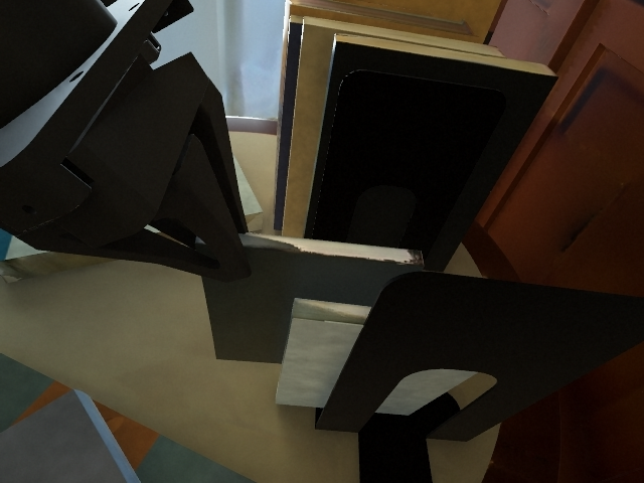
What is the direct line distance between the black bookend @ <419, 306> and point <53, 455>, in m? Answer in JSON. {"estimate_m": 0.184}
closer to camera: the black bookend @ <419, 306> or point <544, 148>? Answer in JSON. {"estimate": "black bookend @ <419, 306>"}
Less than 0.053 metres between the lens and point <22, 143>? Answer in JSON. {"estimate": false}
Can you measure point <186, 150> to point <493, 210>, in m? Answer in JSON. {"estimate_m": 0.495}
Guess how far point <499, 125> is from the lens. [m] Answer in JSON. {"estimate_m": 0.284}
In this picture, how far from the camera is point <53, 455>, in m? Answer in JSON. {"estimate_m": 0.181}
